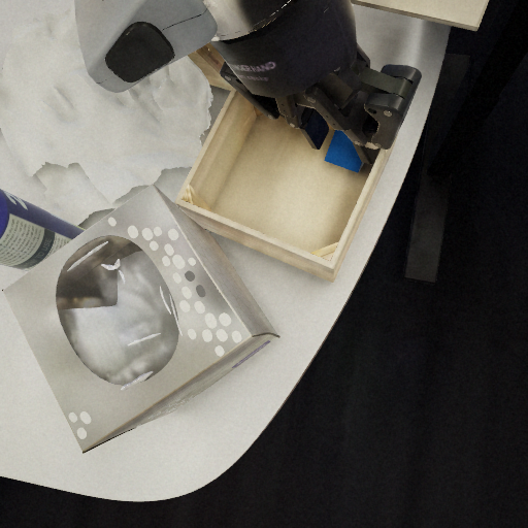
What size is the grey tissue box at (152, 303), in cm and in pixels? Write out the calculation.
True span ≈ 14.1 cm
Edges: (45, 377), (225, 254)
Apparent span = √((225 − 45)² + (377 − 254)²) = 218 px
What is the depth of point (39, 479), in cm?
35.7
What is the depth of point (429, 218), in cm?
100.5
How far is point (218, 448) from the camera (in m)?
0.338
